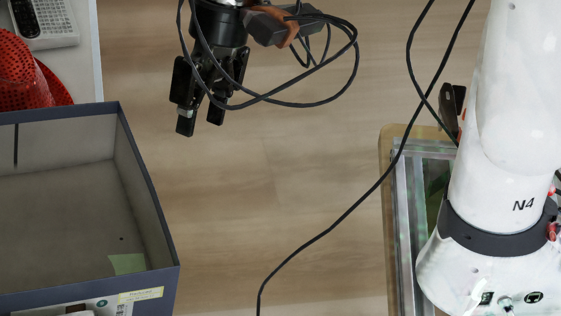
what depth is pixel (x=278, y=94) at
9.6 ft
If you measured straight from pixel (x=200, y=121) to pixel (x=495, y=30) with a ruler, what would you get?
5.3 ft
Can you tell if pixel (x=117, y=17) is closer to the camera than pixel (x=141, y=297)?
no
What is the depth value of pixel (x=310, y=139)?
9.3 ft
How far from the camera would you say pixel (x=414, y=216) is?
5.5 ft
